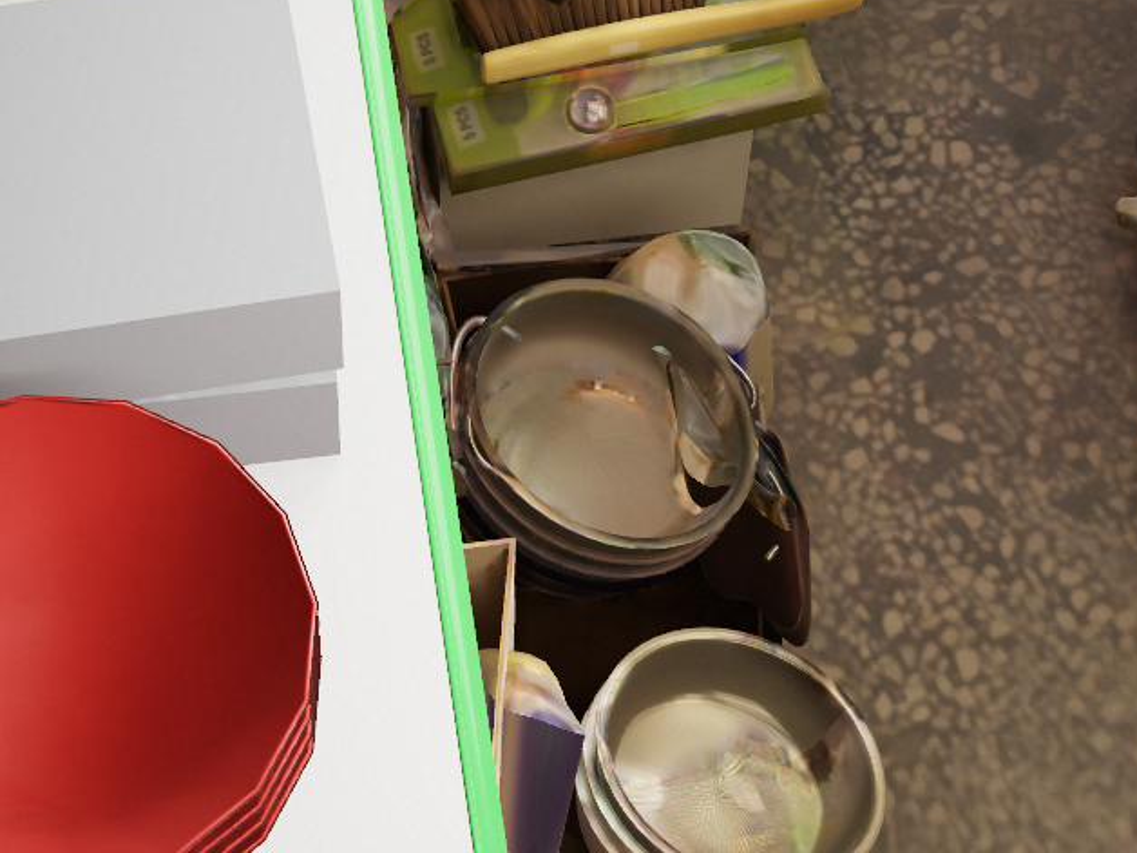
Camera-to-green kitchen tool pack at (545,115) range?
3.43 metres
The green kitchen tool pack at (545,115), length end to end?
0.32 metres
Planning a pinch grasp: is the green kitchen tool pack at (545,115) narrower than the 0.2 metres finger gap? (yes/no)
Yes
